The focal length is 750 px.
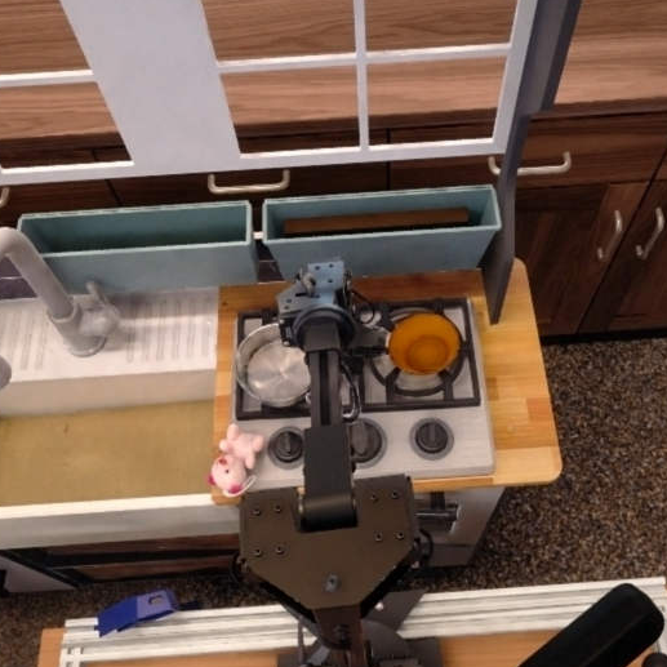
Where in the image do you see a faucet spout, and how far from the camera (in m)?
[34,268], 0.764 m

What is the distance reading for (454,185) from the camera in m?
0.991

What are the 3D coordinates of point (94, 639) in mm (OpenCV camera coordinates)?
(-234, 301, 743)

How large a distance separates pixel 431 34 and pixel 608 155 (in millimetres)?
273

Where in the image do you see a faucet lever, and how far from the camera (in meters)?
(103, 323), 0.866 meters

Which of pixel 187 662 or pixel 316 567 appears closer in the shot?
pixel 316 567

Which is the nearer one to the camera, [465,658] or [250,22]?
[465,658]

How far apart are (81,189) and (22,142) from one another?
0.101 m

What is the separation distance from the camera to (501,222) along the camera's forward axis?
2.572 feet

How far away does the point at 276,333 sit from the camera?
2.810 feet

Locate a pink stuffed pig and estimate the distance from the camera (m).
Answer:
(235,447), 0.808 m

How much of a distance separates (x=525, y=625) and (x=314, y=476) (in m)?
0.395

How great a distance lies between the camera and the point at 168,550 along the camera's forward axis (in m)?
1.135

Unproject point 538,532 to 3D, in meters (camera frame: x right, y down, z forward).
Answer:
(0.360, 0.349, 1.296)

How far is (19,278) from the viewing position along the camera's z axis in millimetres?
911

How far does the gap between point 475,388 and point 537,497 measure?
579mm

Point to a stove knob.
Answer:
(287, 440)

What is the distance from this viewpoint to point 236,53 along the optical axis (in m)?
0.925

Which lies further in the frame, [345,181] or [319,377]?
[345,181]

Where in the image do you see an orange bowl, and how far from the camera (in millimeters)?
[423, 338], 860 millimeters

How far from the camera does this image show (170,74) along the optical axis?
0.638 m

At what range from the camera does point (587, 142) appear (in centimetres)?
92.4
